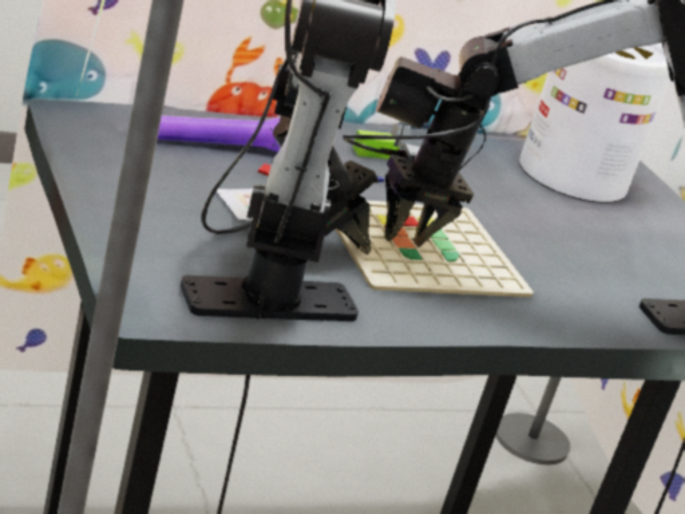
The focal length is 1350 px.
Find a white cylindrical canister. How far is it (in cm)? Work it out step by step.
Location: (606, 146)
Endpoints: (568, 196), (611, 68)
Span in the image = sqrt((611 - 568)^2 + (196 - 68)^2) = 135 px
True span: about 20.7 cm
Depth = focal length * true span / span in the image = 1350 * 20.7 / 135 = 207.0 cm
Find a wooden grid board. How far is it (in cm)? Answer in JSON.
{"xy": [388, 265], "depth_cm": 168.8}
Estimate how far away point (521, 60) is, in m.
1.60
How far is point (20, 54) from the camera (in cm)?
319.3
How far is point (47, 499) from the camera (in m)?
2.19
